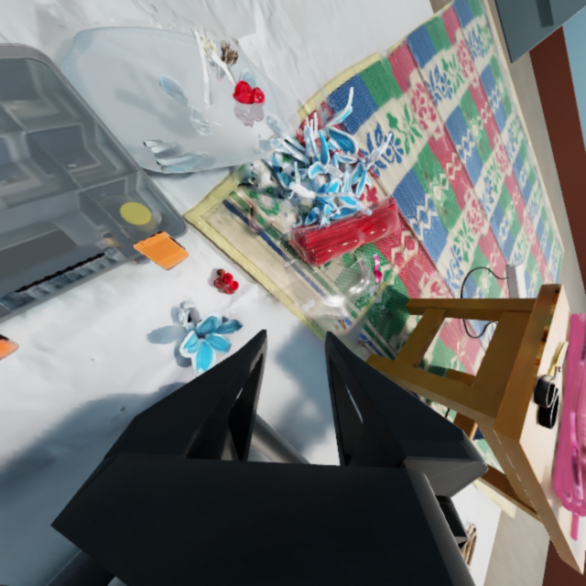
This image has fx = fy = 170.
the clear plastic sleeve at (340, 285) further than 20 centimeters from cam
yep
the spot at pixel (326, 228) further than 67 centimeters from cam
nope
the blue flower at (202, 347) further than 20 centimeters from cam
yep
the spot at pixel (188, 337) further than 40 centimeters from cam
nope
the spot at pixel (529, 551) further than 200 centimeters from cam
nope
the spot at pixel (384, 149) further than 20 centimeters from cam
yep
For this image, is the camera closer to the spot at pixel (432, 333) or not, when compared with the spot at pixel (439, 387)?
nope
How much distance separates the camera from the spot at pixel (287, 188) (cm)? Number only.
34.4
